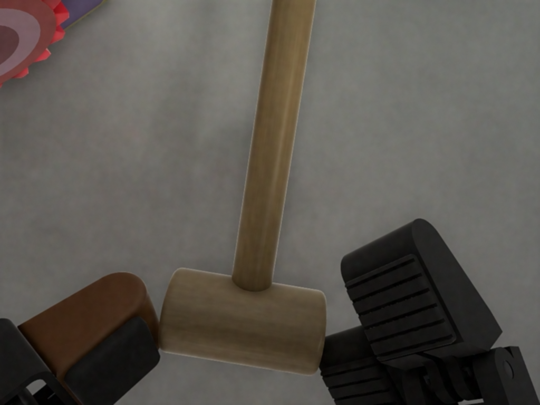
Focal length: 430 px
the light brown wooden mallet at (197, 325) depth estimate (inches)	4.5
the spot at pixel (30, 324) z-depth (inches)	4.1
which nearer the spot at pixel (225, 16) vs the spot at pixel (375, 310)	spot at pixel (375, 310)
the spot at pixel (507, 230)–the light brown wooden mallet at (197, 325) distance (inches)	5.2
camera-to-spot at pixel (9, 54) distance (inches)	5.4
